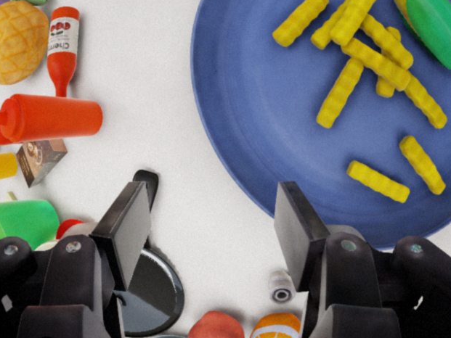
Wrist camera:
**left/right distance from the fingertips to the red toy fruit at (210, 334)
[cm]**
Just about 0.4 centimeters left.

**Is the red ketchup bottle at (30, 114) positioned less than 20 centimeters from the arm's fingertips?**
Yes.

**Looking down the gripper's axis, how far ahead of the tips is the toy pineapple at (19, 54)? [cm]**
Still 12.8 centimeters.

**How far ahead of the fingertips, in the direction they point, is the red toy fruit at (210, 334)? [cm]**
2.1 centimeters ahead.

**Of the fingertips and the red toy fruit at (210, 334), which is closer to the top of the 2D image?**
The fingertips are closer to the top edge than the red toy fruit at (210, 334).

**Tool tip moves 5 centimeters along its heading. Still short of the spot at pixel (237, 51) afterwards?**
Yes.

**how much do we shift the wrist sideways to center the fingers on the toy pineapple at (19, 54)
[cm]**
I'd say 20.8 centimeters left.

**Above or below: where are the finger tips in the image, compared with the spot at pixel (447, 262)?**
The finger tips appear above the spot at pixel (447, 262) in the image.

